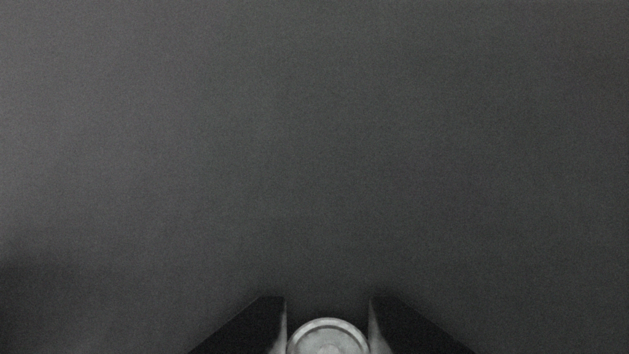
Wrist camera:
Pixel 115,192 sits 0.120 m from the camera.
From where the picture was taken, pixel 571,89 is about 0.128 m away.
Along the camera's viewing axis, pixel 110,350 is 0.109 m out.
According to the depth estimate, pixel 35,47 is 0.133 m from the camera.
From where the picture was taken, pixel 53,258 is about 0.115 m away.
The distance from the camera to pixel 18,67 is 0.131 m.
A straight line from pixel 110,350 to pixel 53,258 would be 0.020 m long.
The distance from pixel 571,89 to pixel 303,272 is 0.065 m.
